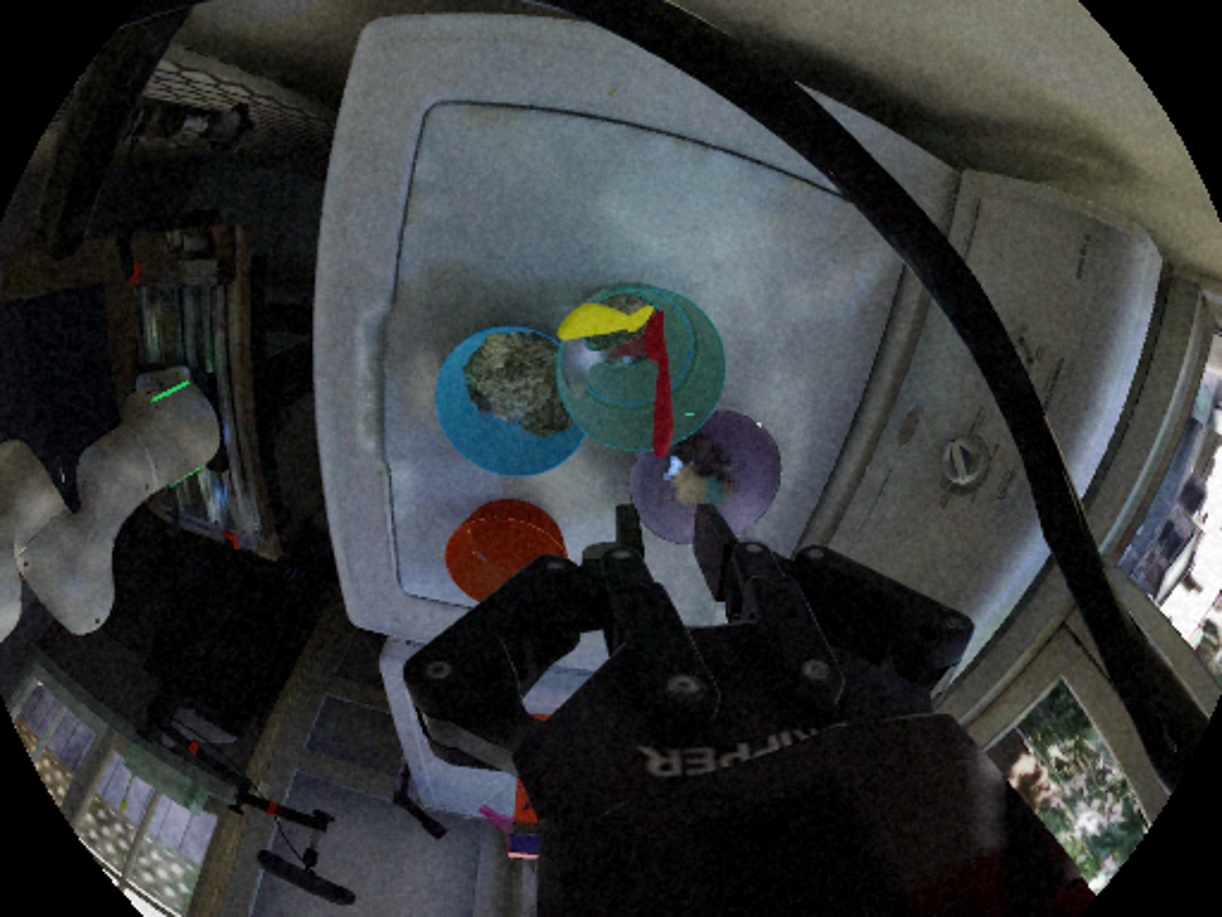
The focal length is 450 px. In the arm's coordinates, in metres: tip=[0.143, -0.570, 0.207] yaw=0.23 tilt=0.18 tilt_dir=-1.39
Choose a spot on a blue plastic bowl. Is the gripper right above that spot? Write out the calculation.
Blue plastic bowl: pixel (459, 426)
Going straight down, the gripper lands at: (633, 403)
Error right in the image ≈ -0.135 m
Error up in the image ≈ -0.037 m
Image right, in the arm's axes = (cos(yaw), sin(yaw)) = (cos(0.23), sin(0.23)) = (0.974, 0.228)
Image up, in the arm's axes = (-sin(yaw), cos(yaw)) = (-0.228, 0.974)
Move = error right × image right + error up × image up = -0.135 × (0.974, 0.228) + (-0.037) × (-0.228, 0.974) = (-0.123, -0.067) m
Goal = tip + move = (0.143, -0.570) + (-0.123, -0.067) = (0.020, -0.637) m
Length of the move = √((-0.123)² + (-0.067)²) = 0.140 m
Lined up (within 0.02 m)? 0.140 ≥ 0.02, so no
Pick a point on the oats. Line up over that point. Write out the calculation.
Oats: pixel (478, 359)
Going straight down, the gripper lands at: (633, 403)
Error right in the image ≈ -0.117 m
Error up in the image ≈ 0.015 m
Image right, in the arm's axes = (cos(yaw), sin(yaw)) = (cos(0.23), sin(0.23)) = (0.974, 0.228)
Image up, in the arm's axes = (-sin(yaw), cos(yaw)) = (-0.228, 0.974)
Move = error right × image right + error up × image up = -0.117 × (0.974, 0.228) + 0.015 × (-0.228, 0.974) = (-0.117, -0.012) m
Goal = tip + move = (0.143, -0.570) + (-0.117, -0.012) = (0.026, -0.582) m
Length of the move = √((-0.117)² + (-0.012)²) = 0.118 m
Lined up before moving (within 0.02 m)? 0.118 ≥ 0.02, so no
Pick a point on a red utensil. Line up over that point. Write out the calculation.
Red utensil: pixel (652, 328)
Going straight down, the gripper lands at: (633, 403)
Error right in the image ≈ 0.015 m
Error up in the image ≈ 0.043 m
Image right, in the arm's axes = (cos(yaw), sin(yaw)) = (cos(0.23), sin(0.23)) = (0.974, 0.228)
Image up, in the arm's axes = (-sin(yaw), cos(yaw)) = (-0.228, 0.974)
Move = error right × image right + error up × image up = 0.015 × (0.974, 0.228) + 0.043 × (-0.228, 0.974) = (0.005, 0.045) m
Goal = tip + move = (0.143, -0.570) + (0.005, 0.045) = (0.148, -0.525) m
Length of the move = √(0.005² + 0.045²) = 0.045 m
Lined up before moving (within 0.02 m)? 0.045 ≥ 0.02, so no
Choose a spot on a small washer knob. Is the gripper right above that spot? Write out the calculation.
Small washer knob: pixel (970, 454)
Going straight down, the gripper lands at: (633, 403)
Error right in the image ≈ 0.289 m
Error up in the image ≈ -0.029 m
Image right, in the arm's axes = (cos(yaw), sin(yaw)) = (cos(0.23), sin(0.23)) = (0.974, 0.228)
Image up, in the arm's axes = (-sin(yaw), cos(yaw)) = (-0.228, 0.974)
Move = error right × image right + error up × image up = 0.289 × (0.974, 0.228) + (-0.029) × (-0.228, 0.974) = (0.288, 0.038) m
Goal = tip + move = (0.143, -0.570) + (0.288, 0.038) = (0.431, -0.532) m
Length of the move = √(0.288² + 0.038²) = 0.290 m
Lined up (within 0.02 m)? 0.290 ≥ 0.02, so no
